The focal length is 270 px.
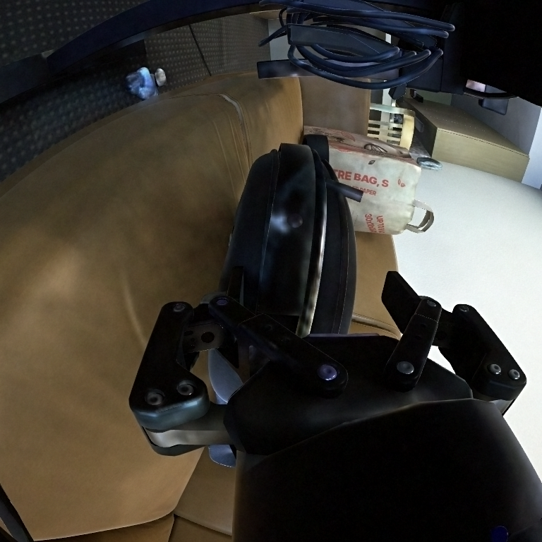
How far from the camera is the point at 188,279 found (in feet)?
0.798

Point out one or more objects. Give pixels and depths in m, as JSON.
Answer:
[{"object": "blue cloth", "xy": [140, 81], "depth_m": 0.599}, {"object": "wooden chair", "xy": [410, 125], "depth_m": 1.317}]

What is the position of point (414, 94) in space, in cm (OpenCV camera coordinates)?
(13.4, -16.4, 18.8)

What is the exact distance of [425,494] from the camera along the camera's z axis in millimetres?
24

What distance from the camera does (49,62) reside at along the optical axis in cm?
28.0

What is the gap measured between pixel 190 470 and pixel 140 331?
0.285m

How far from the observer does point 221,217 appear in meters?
0.306

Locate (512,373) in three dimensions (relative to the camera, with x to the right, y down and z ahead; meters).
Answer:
(0.089, 0.038, 0.065)

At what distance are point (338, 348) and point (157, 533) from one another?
0.439 metres

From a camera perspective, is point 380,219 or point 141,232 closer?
point 141,232

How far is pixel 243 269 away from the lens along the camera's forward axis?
0.497ft

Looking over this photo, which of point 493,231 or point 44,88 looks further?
point 493,231

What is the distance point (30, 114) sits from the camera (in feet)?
1.113

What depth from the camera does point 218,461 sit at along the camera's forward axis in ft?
1.255

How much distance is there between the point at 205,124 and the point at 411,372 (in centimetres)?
33.1

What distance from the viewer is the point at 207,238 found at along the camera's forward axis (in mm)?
276

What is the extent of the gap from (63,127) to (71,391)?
2.076 feet
